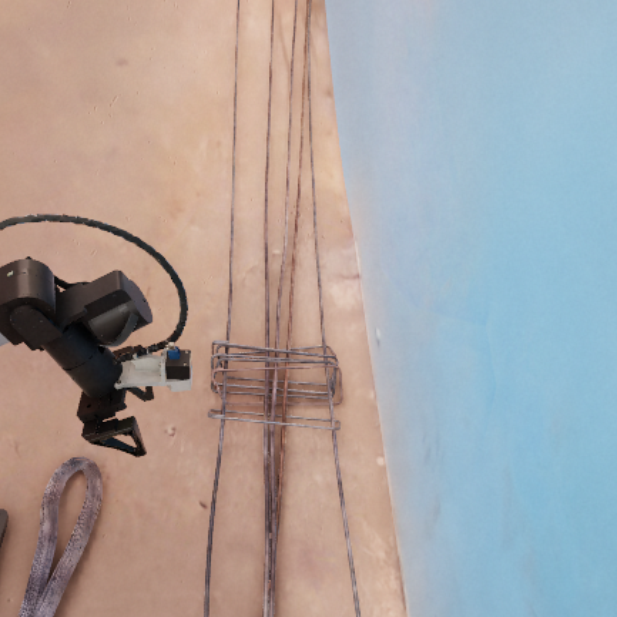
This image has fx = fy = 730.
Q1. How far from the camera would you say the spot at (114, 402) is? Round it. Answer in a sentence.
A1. The spot at (114, 402) sits about 88cm away.

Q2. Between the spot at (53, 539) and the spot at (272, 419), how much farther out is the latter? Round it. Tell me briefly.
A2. Just about 23cm.

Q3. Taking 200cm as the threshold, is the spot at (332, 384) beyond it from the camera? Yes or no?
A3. No

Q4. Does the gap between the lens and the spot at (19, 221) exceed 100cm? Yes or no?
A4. No

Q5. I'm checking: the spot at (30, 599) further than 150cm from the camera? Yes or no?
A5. No

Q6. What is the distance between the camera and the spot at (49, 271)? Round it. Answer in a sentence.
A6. I'd estimate 83cm.

